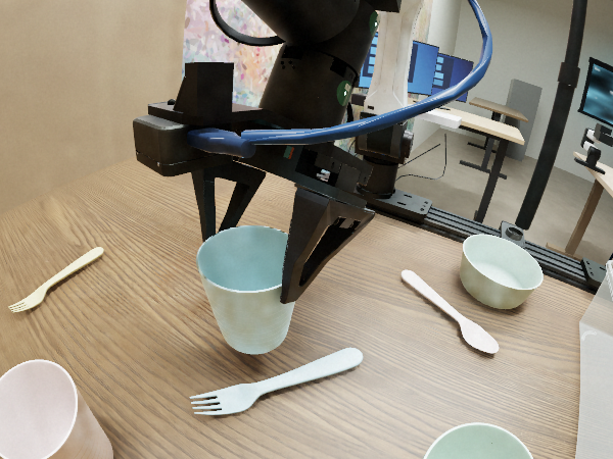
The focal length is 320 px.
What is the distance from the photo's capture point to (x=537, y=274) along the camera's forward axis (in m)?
0.342

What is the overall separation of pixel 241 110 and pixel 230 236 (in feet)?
0.411

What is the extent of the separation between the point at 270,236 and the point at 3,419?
249 mm

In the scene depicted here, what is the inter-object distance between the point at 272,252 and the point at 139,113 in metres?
0.628

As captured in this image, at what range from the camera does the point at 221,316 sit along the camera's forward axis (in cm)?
21.6

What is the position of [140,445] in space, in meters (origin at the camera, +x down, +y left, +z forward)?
(0.166, 0.130, 0.187)

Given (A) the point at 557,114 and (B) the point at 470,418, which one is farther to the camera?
(A) the point at 557,114

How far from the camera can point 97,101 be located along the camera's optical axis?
0.558m

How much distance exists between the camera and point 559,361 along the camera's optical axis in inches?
10.57

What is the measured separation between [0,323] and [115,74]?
0.557 m

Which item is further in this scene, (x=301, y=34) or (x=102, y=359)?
(x=102, y=359)

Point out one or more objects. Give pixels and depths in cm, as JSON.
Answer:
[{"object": "pale green bowl", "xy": [486, 268], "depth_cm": 41.1}, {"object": "spoon", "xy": [476, 341], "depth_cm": 30.0}, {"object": "light blue fork", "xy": [334, 365], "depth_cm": 26.6}, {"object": "pink cup", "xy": [35, 431], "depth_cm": 14.3}, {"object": "yellow fork", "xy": [86, 258], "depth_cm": 35.6}]

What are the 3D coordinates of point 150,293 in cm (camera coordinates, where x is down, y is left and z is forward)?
(7.2, 17.7, 33.2)

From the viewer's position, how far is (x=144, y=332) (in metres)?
0.285

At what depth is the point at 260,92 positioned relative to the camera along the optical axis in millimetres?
1038

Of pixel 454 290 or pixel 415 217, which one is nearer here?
pixel 454 290

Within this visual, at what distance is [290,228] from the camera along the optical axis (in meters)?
0.174

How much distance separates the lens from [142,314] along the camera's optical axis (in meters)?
0.304
